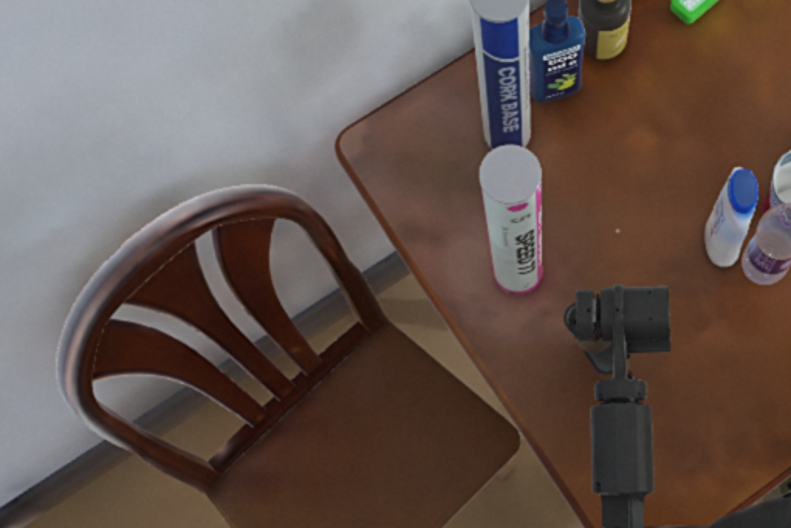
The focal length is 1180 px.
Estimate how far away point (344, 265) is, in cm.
178.9
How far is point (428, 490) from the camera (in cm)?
193.4
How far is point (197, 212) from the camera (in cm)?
147.6
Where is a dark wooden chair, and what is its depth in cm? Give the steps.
Location: (311, 522)
Edges: (189, 485), (376, 296)
Size in pixels = sqrt((376 - 189)^2 + (485 - 296)^2) = 266 px
True size ≈ 41.9 cm
Distance from the camera = focal length * true size / size in pixels = 1180 * 41.9 / 266 = 185.9 cm
